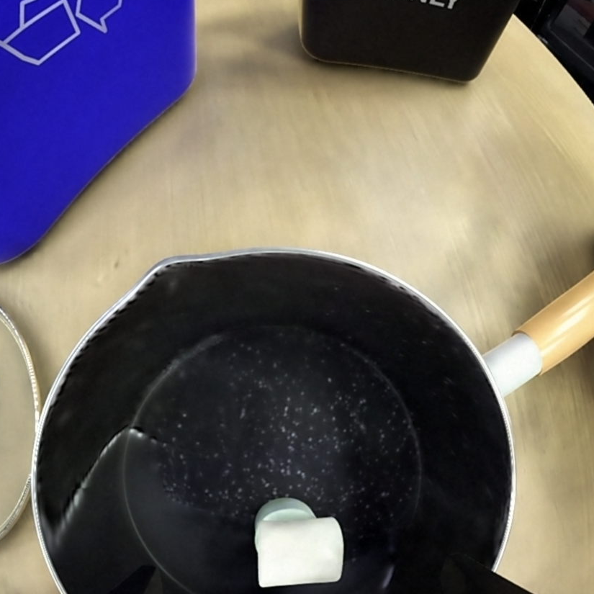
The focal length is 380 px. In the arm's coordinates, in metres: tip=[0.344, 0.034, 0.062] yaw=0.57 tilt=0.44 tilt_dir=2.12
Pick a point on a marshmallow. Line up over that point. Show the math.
Marshmallow: at (280, 545)
Where the gripper would land: (295, 549)
Error right in the picture ≈ -0.006 m
Error up in the picture ≈ 0.002 m
Picture right, in the arm's axes = (cos(yaw), sin(yaw)) = (cos(0.57), sin(0.57)) = (0.842, 0.540)
Picture up, in the arm's axes = (-sin(yaw), cos(yaw)) = (-0.540, 0.842)
Move = error right × picture right + error up × picture up = -0.006 × (0.842, 0.540) + 0.002 × (-0.540, 0.842) = (-0.006, -0.002) m
Goal = tip + move = (0.344, 0.034) + (-0.006, -0.002) = (0.338, 0.032) m
Length of the move = √((-0.006)² + (-0.002)²) = 0.006 m
Lined up before moving (within 0.02 m)? 0.006 < 0.02, so yes
